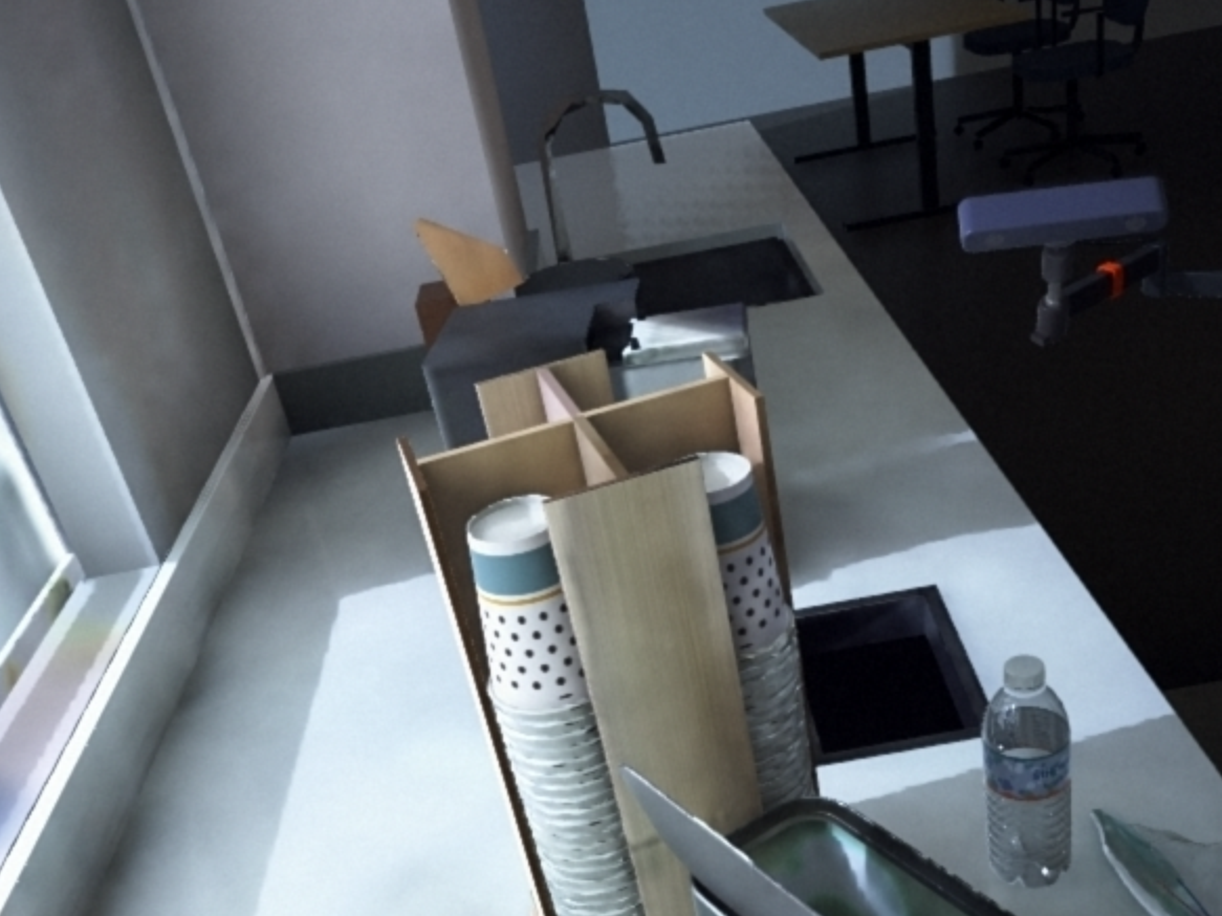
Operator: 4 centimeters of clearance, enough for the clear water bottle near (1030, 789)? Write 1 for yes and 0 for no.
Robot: 0
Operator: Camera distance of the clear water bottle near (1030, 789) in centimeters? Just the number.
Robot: 99.9
